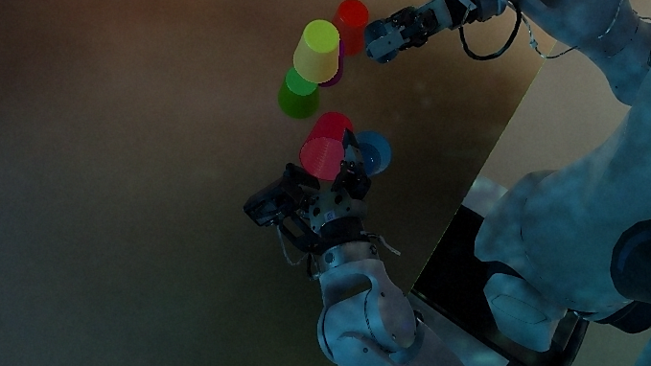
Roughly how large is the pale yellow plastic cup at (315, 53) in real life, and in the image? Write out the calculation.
Actual span ≈ 10.2 cm
Opposite edges: (314, 83), (318, 20)
Apparent span = √((318 − 314)² + (83 − 20)²) = 63 px
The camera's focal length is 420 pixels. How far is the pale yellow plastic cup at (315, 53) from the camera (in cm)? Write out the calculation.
Distance = focal length × actual span ÷ apparent span = 420 × 10.2 ÷ 63 = 68.0 cm
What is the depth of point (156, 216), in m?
0.714
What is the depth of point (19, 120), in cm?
69.1
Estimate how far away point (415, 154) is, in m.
0.832
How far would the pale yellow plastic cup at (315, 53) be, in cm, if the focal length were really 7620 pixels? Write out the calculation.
Distance = focal length × actual span ÷ apparent span = 7620 × 10.2 ÷ 63 = 1233.7 cm
